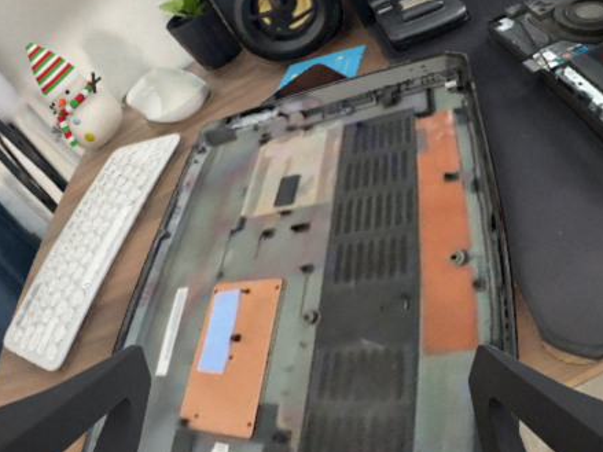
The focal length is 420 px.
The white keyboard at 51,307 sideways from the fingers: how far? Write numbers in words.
left: ten inches
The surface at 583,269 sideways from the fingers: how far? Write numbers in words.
right: five inches
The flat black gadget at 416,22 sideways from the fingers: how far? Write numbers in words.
right: four inches
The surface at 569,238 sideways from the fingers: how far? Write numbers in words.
right: five inches
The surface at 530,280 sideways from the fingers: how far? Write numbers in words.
right: four inches
